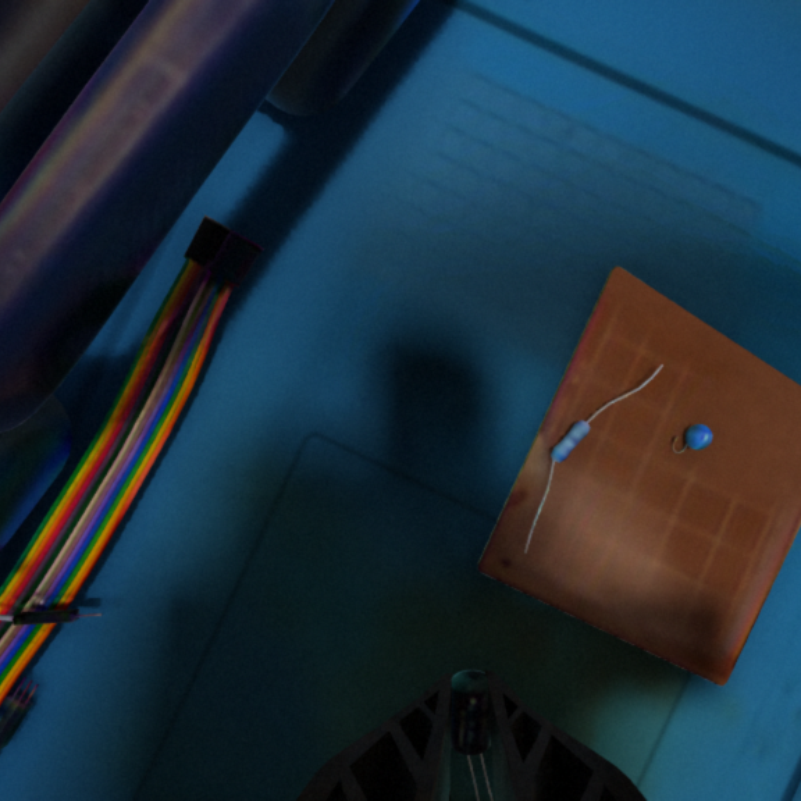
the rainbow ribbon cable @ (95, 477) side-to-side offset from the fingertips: left by 9.8 cm
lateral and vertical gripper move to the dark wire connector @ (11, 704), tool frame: left by 11.9 cm and down by 1.1 cm
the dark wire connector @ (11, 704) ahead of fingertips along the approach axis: 1.9 cm
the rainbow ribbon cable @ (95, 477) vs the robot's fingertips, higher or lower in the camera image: higher
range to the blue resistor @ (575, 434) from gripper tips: 6.7 cm
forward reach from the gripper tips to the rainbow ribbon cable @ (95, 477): 1.8 cm
